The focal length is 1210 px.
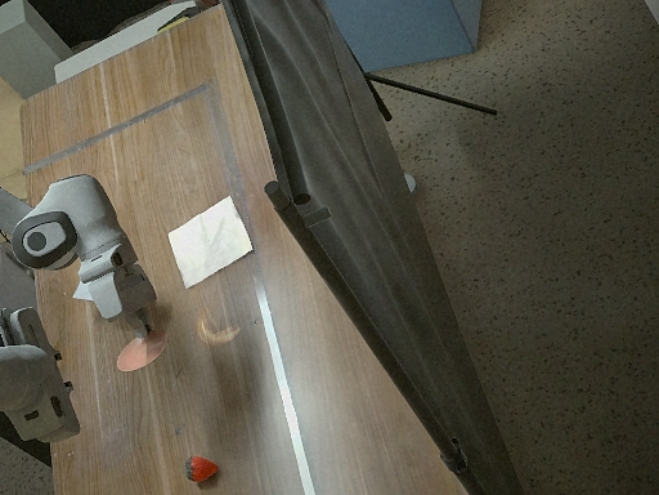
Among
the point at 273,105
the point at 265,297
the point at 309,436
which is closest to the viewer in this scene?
the point at 273,105

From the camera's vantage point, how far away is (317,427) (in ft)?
6.70

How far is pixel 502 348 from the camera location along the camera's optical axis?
2.97m

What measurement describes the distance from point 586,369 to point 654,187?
51.5cm

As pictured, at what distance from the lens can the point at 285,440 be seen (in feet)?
6.74

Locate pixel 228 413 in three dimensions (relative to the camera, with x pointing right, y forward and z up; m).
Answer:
(-0.178, 2.128, -0.291)

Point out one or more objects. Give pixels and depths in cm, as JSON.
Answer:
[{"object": "white napkin", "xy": [216, 227], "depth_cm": 235.4}, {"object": "pink round plate", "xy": [138, 352], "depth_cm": 202.6}]

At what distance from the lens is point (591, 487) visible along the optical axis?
2711mm

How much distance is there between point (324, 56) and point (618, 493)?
116.7 cm

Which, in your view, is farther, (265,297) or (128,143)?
(128,143)

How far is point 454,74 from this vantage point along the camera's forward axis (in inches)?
136.79

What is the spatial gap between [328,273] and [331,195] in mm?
293

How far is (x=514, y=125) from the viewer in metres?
3.30

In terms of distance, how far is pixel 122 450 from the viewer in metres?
2.18

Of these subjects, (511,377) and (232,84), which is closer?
(232,84)

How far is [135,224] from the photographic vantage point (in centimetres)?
244.5

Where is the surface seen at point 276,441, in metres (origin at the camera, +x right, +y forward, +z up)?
(-0.091, 2.061, -0.330)

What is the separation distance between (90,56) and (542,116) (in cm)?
137.0
